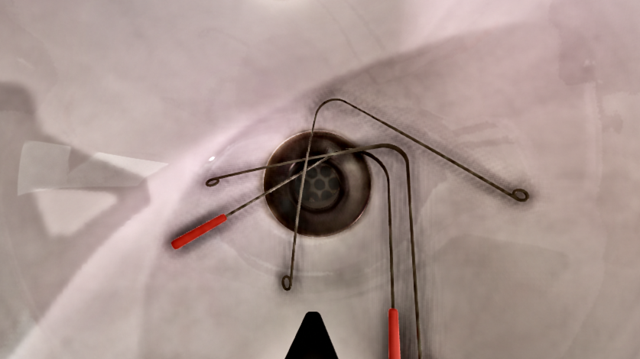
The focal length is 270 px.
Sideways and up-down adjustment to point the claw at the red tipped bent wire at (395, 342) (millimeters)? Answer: Right: 39 mm, down: 31 mm.
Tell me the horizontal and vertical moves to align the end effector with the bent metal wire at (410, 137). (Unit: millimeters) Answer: Right: 58 mm, up: 56 mm.
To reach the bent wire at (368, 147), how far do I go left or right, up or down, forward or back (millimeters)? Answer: Right: 36 mm, up: 46 mm, forward: 105 mm.
